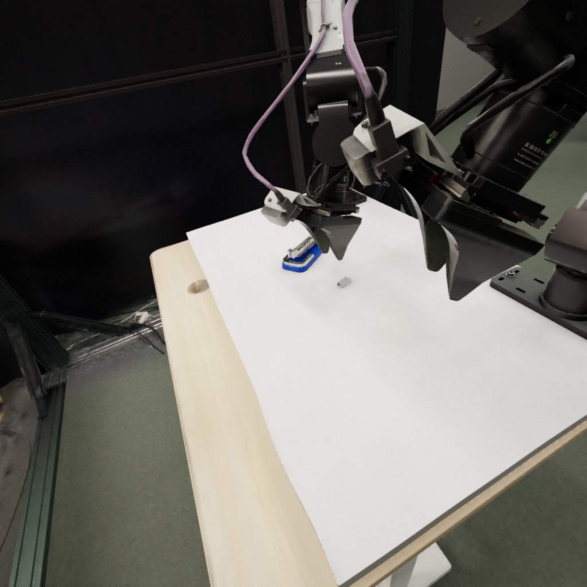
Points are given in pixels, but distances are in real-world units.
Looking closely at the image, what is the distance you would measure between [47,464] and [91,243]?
0.947 meters

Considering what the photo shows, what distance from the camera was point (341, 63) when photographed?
419 millimetres

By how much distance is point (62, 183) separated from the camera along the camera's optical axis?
135.6 centimetres

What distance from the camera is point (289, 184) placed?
1.906 m

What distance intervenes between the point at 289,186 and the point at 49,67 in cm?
117.1

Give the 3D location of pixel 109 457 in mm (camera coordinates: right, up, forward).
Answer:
(-631, -560, 1078)

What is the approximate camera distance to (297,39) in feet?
5.063

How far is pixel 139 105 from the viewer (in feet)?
4.480

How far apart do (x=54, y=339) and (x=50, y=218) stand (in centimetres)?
54.4

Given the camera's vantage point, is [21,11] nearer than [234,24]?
Yes

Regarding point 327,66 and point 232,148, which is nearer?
point 327,66

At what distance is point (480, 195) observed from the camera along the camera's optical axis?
0.702ft

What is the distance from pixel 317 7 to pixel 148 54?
45.86 inches

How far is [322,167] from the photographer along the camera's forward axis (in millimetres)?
466

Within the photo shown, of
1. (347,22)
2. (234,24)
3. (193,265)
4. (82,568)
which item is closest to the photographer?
(347,22)

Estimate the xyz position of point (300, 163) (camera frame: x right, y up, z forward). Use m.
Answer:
(0.032, 0.633, 1.527)

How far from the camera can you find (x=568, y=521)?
770 millimetres
